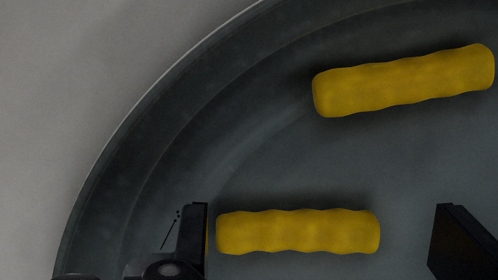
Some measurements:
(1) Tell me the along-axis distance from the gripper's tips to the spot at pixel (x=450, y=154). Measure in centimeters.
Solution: 1.8 centimeters
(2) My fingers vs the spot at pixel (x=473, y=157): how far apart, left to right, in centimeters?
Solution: right by 5.4 centimeters
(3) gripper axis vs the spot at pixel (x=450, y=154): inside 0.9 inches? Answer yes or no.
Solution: no
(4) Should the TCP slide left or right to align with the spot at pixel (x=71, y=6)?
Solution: left
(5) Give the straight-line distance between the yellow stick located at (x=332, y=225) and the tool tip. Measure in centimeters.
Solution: 0.9 centimeters
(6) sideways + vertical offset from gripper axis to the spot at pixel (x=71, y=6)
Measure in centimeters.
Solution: left by 7.5 centimeters / up by 6.2 centimeters
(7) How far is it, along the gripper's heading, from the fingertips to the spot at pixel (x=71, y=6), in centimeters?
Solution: 2.4 centimeters
